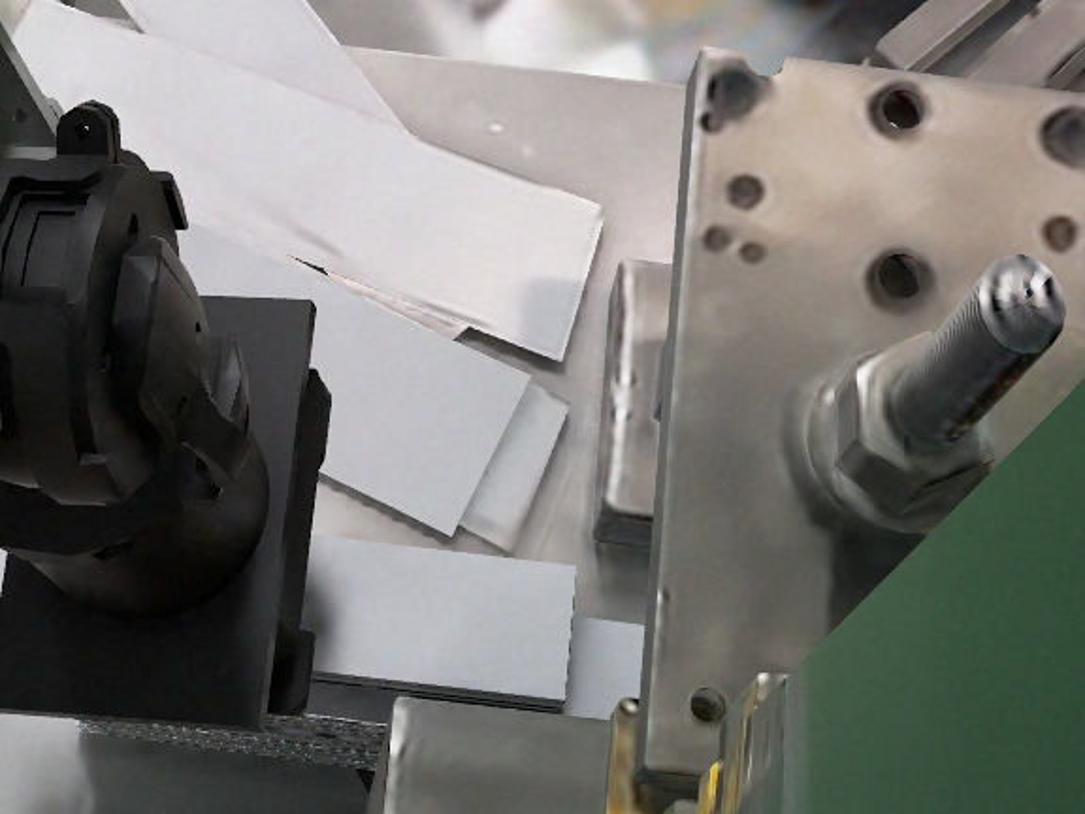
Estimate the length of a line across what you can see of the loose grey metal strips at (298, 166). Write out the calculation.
True span ≈ 5.1 cm
Edges: (269, 246), (323, 101)
Span in pixels = √((323 - 269)² + (246 - 101)²) = 155 px
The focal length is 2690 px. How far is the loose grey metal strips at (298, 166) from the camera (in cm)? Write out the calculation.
Distance = focal length · true span / span in pixels = 2690 · 5.1 / 155 = 88.5 cm
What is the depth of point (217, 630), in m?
0.61
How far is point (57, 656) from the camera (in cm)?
61.3
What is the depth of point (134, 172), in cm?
49.8
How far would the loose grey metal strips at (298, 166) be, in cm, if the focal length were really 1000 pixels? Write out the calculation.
Distance = focal length · true span / span in pixels = 1000 · 5.1 / 155 = 32.9 cm
